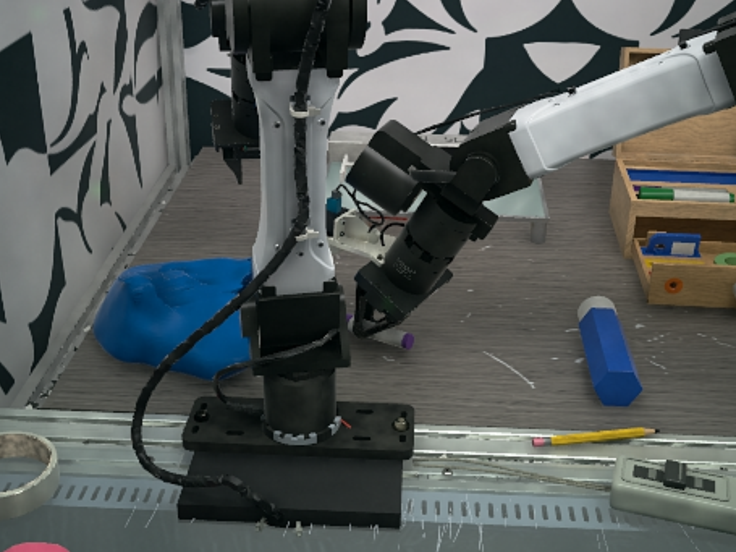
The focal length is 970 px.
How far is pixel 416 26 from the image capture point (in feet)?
4.871

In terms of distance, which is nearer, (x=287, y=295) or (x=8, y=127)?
(x=287, y=295)

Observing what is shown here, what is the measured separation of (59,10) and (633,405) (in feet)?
2.473

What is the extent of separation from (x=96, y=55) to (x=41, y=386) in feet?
1.441

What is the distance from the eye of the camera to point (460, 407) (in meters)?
0.928

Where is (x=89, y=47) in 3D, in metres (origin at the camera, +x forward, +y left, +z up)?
(1.202, 0.344, 0.282)

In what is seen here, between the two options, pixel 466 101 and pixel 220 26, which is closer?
pixel 220 26

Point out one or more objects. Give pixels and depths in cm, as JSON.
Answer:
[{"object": "blue tag", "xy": [673, 246], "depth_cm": 116.1}, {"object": "pencil", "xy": [570, 437], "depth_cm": 87.4}, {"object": "switch box", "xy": [699, 491], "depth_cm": 77.2}, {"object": "blue hexagonal prism", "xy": [596, 326], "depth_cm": 98.5}, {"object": "purple-capped marker", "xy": [406, 337], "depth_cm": 99.6}]

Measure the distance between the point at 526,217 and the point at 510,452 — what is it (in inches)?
17.05

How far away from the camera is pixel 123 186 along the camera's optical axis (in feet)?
4.480

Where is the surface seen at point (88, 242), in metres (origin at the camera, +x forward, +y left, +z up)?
(1.228, 0.353, 0.043)

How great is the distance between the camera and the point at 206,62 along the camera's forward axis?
60.27 inches

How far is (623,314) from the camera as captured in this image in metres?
1.086

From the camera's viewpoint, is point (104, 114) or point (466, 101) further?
point (466, 101)

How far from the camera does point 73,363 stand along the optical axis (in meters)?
0.992

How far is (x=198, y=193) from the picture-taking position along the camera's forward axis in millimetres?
1385

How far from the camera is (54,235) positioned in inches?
43.77

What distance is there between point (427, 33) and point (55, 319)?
2.350ft
